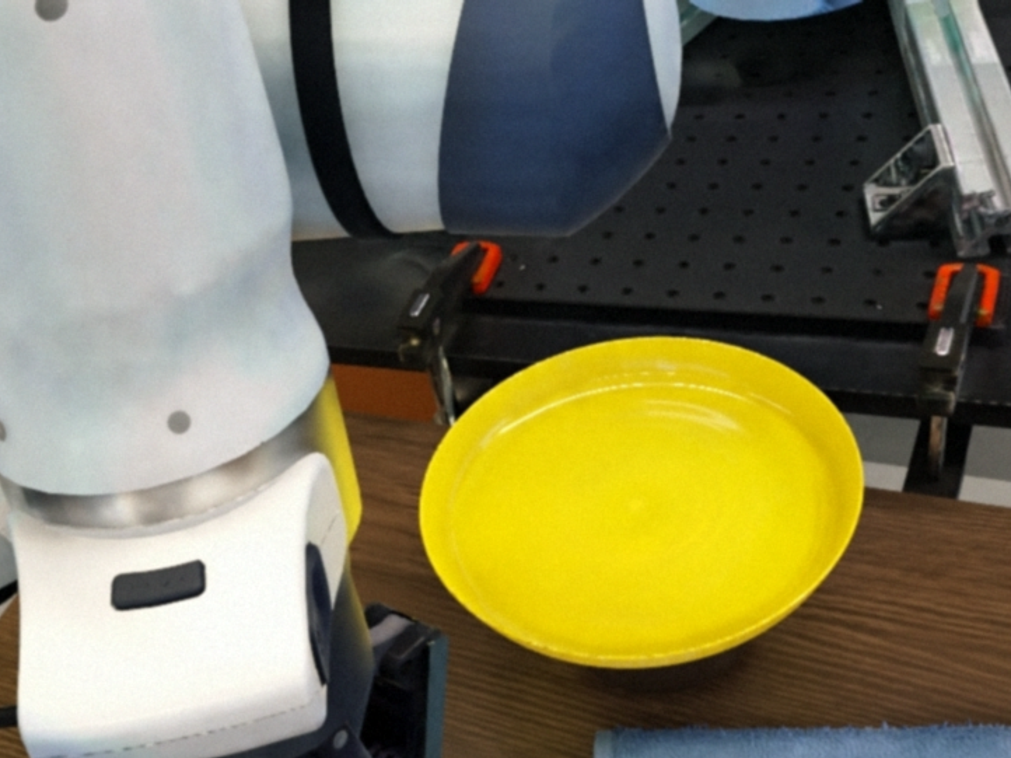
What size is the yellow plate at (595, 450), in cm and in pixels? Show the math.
True size ≈ 18.4 cm
Edges: (420, 502), (862, 502)
Size in the image = 862 - 420 = 442 px
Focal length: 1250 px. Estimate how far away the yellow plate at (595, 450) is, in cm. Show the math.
Depth = focal length * true size / size in the image = 1250 * 18.4 / 442 = 52.0 cm
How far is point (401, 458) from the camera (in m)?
0.70
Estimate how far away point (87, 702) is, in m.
0.26
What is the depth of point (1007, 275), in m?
0.63
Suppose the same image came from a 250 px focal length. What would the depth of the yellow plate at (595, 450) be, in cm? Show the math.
Depth = focal length * true size / size in the image = 250 * 18.4 / 442 = 10.4 cm
